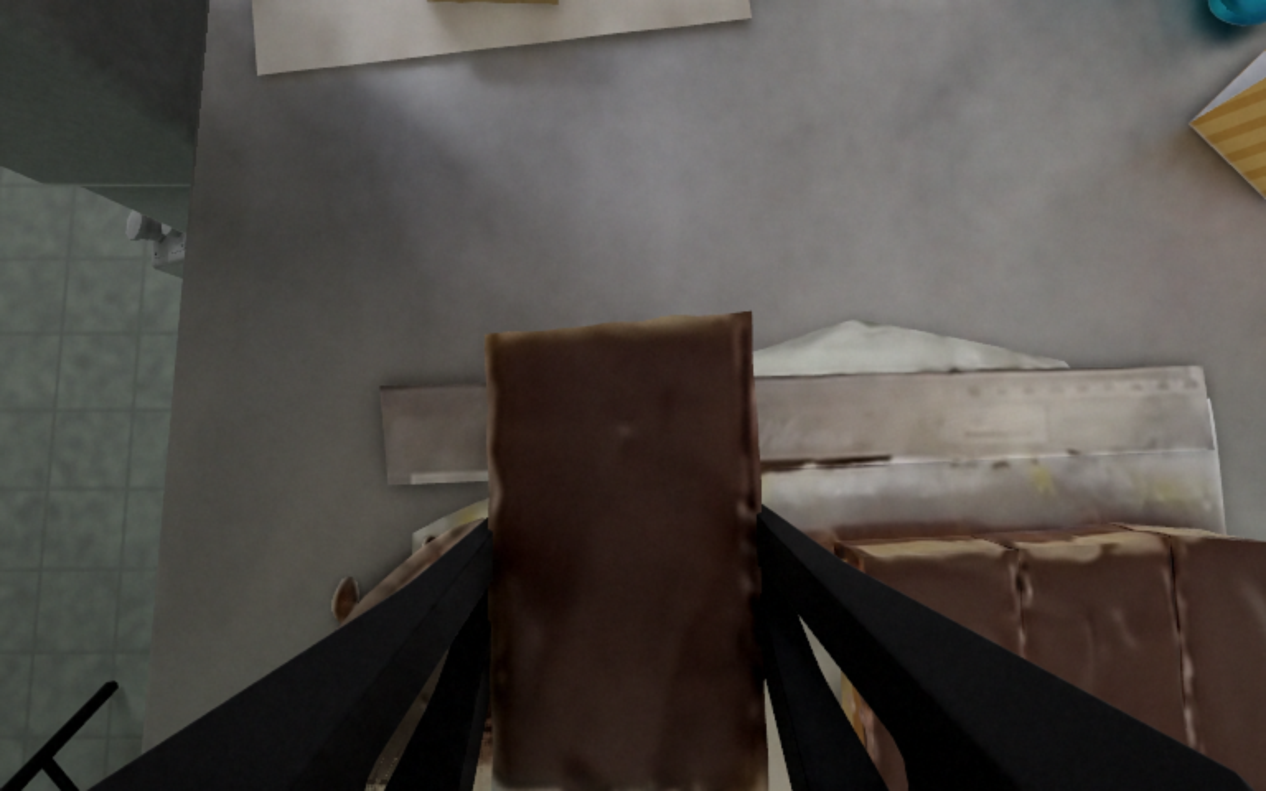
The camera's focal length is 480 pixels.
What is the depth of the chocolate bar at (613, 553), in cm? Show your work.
True size ≈ 5.3 cm
Edge pixels: (493, 556), (756, 551)
Size in pixels = √((756 - 493)² + (556 - 551)²) = 263 px
Distance from the camera = focal length × true size / size in pixels = 480 × 5.3 / 263 = 9.7 cm
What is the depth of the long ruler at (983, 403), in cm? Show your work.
True size ≈ 3.4 cm
Edge pixels: (982, 371), (986, 459)
Size in pixels = √((986 - 982)² + (459 - 371)²) = 88 px
Distance from the camera = focal length × true size / size in pixels = 480 × 3.4 / 88 = 18.5 cm
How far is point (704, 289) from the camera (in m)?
0.20
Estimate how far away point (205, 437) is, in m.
0.19
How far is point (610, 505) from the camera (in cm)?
9.8
